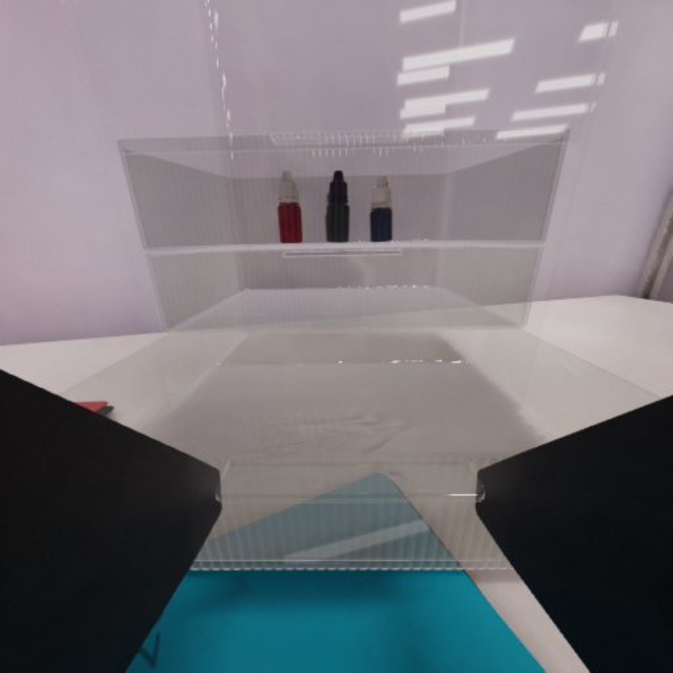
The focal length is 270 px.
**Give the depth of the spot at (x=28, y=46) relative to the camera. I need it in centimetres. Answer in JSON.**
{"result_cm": 27.7}

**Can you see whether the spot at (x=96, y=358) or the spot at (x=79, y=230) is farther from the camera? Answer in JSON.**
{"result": "spot at (x=79, y=230)"}

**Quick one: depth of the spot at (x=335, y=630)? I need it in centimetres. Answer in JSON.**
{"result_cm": 7.9}

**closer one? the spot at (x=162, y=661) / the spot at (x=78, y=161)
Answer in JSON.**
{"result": "spot at (x=162, y=661)"}

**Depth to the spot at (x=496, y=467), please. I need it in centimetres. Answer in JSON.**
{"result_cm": 6.1}

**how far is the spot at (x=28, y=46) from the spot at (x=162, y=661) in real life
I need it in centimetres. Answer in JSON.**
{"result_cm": 51.0}

